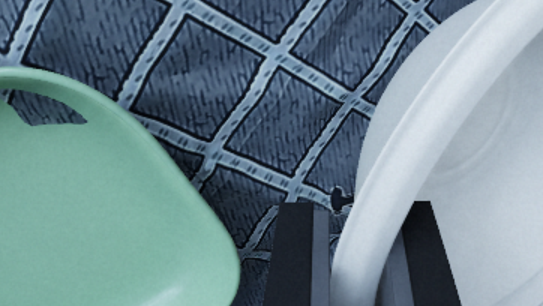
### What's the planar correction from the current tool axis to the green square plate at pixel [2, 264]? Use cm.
It's 13.5 cm to the left and 5.4 cm down in the gripper's frame.

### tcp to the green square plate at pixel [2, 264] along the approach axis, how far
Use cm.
About 2.6 cm along the axis.

